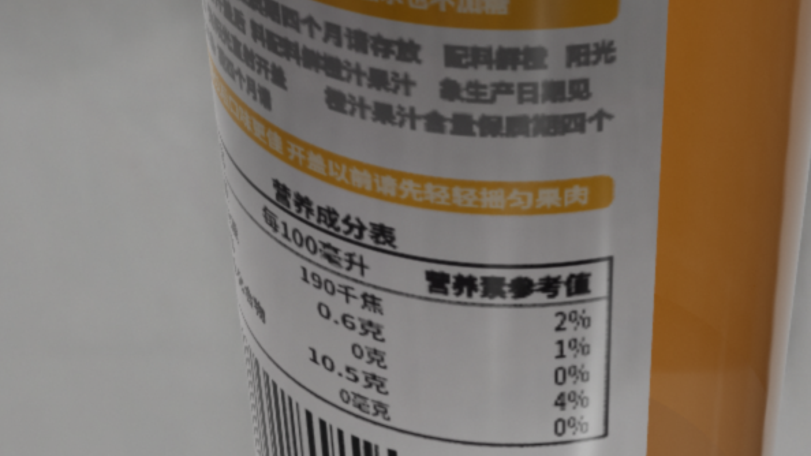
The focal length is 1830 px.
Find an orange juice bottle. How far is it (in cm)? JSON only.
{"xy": [529, 17], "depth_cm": 12.7}
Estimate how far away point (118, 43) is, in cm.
19.5
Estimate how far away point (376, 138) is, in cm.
13.6
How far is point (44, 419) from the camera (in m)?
0.232
